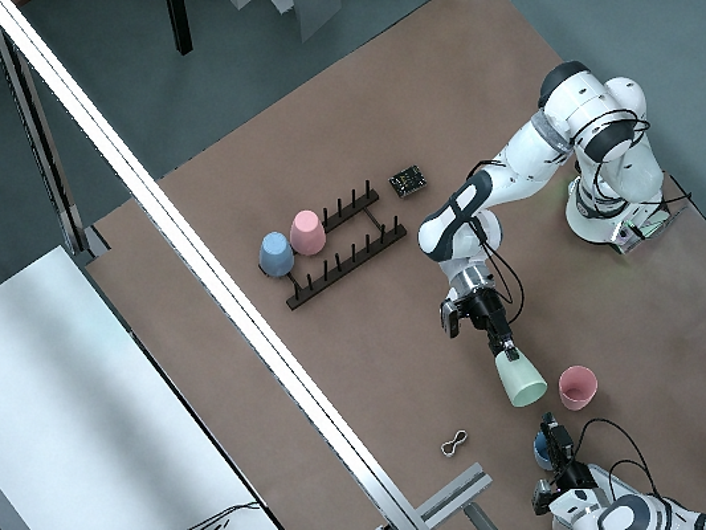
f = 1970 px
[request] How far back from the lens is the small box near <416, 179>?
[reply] 4.53 meters
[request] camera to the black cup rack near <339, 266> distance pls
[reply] 4.43 meters
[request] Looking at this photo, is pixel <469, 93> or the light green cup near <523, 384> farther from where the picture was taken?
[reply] pixel <469, 93>
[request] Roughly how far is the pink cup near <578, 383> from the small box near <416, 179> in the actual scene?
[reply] 0.61 meters
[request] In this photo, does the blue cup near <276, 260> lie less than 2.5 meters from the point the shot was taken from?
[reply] no
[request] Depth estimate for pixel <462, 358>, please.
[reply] 4.39 meters
